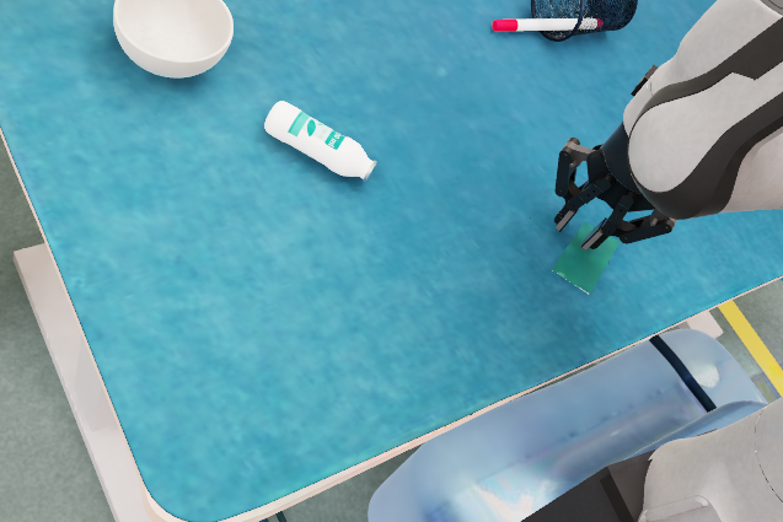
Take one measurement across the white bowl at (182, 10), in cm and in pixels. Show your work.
Real size ≈ 11.9 cm
Opposite edges: (114, 25), (233, 25)
Apparent size = 233 - 114 = 119 px
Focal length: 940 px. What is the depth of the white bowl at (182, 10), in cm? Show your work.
Distance from the camera = focal length * real size / apparent size = 940 * 11.9 / 119 = 94.0 cm
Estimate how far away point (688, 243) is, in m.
1.055
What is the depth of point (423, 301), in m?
0.910
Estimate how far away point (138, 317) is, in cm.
81.6
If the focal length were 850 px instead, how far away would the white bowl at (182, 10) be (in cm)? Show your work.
Distance from the camera = focal length * real size / apparent size = 850 * 11.9 / 119 = 85.0 cm
